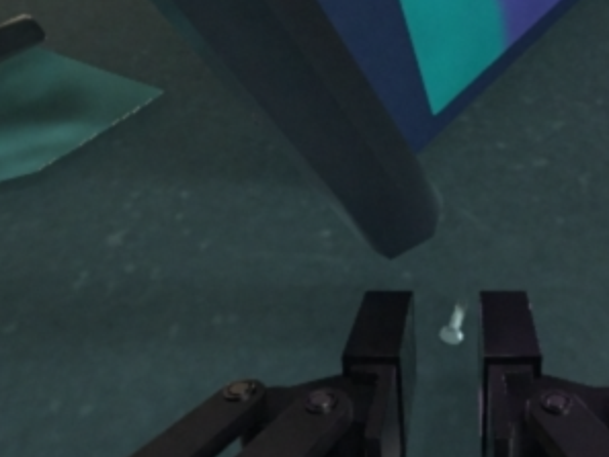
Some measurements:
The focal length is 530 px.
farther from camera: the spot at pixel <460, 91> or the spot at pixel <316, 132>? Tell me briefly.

The spot at pixel <460, 91> is the more distant one.

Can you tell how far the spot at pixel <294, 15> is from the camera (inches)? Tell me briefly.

Looks like 2.6 inches.

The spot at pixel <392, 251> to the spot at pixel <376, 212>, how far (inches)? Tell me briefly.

Best guess: 0.3 inches.

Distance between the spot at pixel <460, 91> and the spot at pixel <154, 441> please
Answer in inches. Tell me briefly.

~4.5 inches

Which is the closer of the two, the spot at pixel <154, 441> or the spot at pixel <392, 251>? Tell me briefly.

That would be the spot at pixel <154, 441>.

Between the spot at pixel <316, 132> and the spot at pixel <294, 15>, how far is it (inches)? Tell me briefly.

Looks like 0.6 inches.

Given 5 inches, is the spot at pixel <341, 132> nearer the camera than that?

Yes

